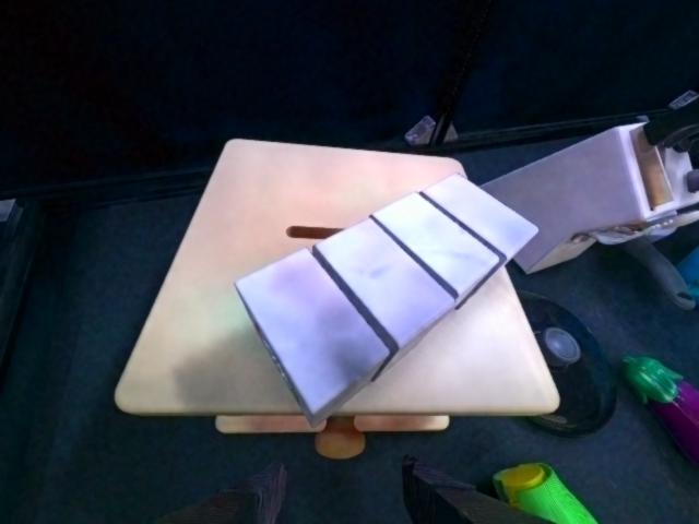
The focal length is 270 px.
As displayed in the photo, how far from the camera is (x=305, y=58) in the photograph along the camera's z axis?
0.815ft

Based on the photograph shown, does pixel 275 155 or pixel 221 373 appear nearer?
pixel 221 373

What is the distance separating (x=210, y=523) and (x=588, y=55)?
578 mm

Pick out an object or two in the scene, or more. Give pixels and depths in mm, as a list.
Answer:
- white block (427, 225): 85 mm
- purple vegetable (680, 428): 184 mm

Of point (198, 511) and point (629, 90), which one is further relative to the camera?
point (629, 90)

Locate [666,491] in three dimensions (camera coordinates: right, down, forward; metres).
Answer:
(0.208, 0.151, 0.176)

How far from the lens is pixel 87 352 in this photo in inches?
7.39

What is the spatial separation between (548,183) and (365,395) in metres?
0.237

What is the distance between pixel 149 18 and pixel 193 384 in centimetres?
25.9

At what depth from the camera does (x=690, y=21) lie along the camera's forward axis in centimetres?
38.4

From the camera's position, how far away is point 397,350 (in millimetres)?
63

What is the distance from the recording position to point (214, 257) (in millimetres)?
115

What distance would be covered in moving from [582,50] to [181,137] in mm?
507

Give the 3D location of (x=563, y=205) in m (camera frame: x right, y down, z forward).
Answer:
(0.173, -0.046, 0.218)

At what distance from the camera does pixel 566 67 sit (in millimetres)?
367

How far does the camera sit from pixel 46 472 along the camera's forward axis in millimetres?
150

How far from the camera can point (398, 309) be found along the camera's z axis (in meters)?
0.067

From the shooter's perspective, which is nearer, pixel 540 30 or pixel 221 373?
pixel 221 373
